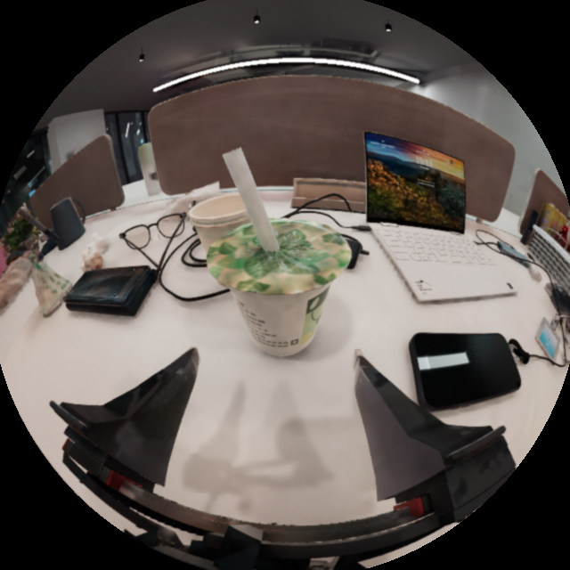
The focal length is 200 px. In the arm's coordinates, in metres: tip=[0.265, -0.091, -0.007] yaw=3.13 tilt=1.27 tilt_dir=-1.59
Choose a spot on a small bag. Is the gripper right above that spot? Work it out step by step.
Small bag: pixel (60, 289)
Where the gripper would land: (277, 395)
Gap right in the picture ≈ -0.423 m
Gap up in the picture ≈ 0.095 m
Picture right, in the arm's axes = (cos(yaw), sin(yaw)) = (cos(3.13), sin(3.13)) = (-1.000, 0.012)
Picture up, in the arm's axes = (-sin(yaw), cos(yaw)) = (-0.012, -1.000)
Move = gap right · picture right + gap up · picture up = -0.423 · (-1.000, 0.012) + 0.095 · (-0.012, -1.000) = (0.422, -0.100) m
Goal = tip + move = (0.265, -0.091) + (0.422, -0.100) = (0.687, -0.191) m
Length of the move = √(0.422² + (-0.100)²) = 0.434 m
Lined up (within 0.02 m)? 0.434 ≥ 0.02, so no
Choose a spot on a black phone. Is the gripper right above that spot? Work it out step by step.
Black phone: pixel (444, 355)
Where the gripper would land: (277, 395)
Gap right in the picture ≈ 0.161 m
Gap up in the picture ≈ 0.018 m
Picture right, in the arm's axes = (cos(yaw), sin(yaw)) = (cos(3.13), sin(3.13)) = (-1.000, 0.012)
Picture up, in the arm's axes = (-sin(yaw), cos(yaw)) = (-0.012, -1.000)
Move = gap right · picture right + gap up · picture up = 0.161 · (-1.000, 0.012) + 0.018 · (-0.012, -1.000) = (-0.161, -0.016) m
Goal = tip + move = (0.265, -0.091) + (-0.161, -0.016) = (0.104, -0.107) m
Length of the move = √((-0.161)² + (-0.016)²) = 0.162 m
Lined up (within 0.02 m)? 0.162 ≥ 0.02, so no
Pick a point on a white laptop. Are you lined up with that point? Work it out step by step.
White laptop: pixel (417, 210)
Where the gripper would land: (277, 395)
Gap right in the picture ≈ 0.282 m
Gap up in the picture ≈ 0.327 m
Picture right, in the arm's axes = (cos(yaw), sin(yaw)) = (cos(3.13), sin(3.13)) = (-1.000, 0.012)
Picture up, in the arm's axes = (-sin(yaw), cos(yaw)) = (-0.012, -1.000)
Move = gap right · picture right + gap up · picture up = 0.282 · (-1.000, 0.012) + 0.327 · (-0.012, -1.000) = (-0.286, -0.324) m
Goal = tip + move = (0.265, -0.091) + (-0.286, -0.324) = (-0.021, -0.415) m
Length of the move = √((-0.286)² + (-0.324)²) = 0.432 m
Lined up (within 0.02 m)? 0.432 ≥ 0.02, so no
